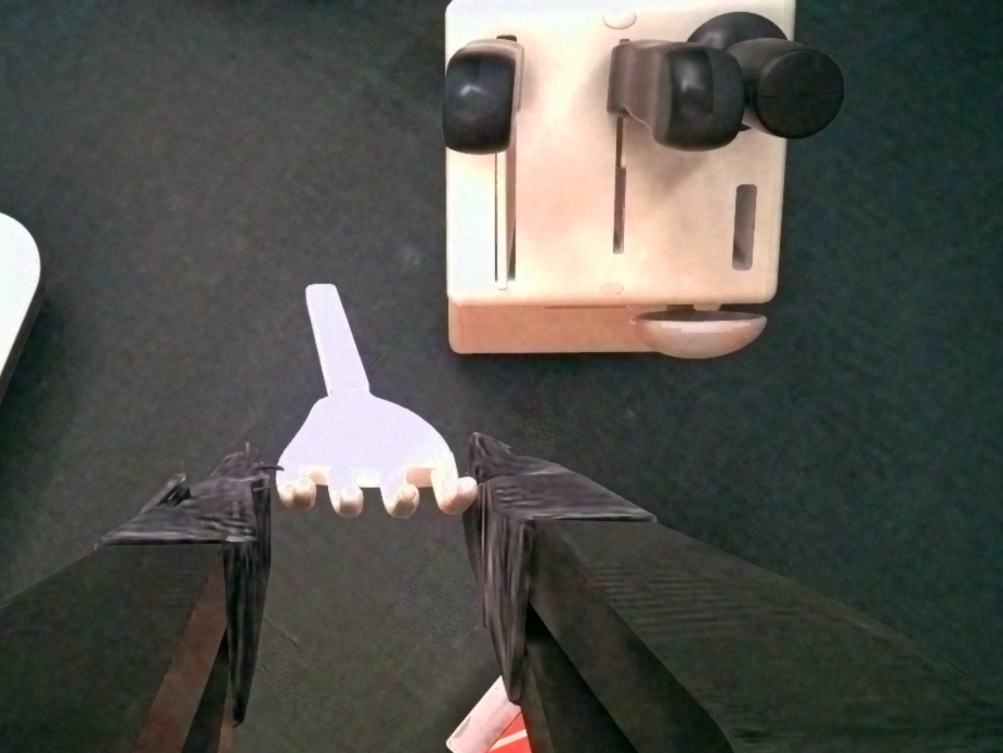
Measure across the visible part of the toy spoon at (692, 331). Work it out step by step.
True span ≈ 2.8 cm
Opposite edges: (633, 331), (761, 331)
Span in pixels = 761 - 633 = 128 px
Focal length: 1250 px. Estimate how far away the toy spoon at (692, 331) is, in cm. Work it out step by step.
Depth = focal length · true span / span in pixels = 1250 · 2.8 / 128 = 27.3 cm
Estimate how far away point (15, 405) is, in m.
0.388
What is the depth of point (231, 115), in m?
0.407
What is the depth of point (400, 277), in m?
0.388
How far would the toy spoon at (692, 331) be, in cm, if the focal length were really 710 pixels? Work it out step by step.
Depth = focal length · true span / span in pixels = 710 · 2.8 / 128 = 15.5 cm
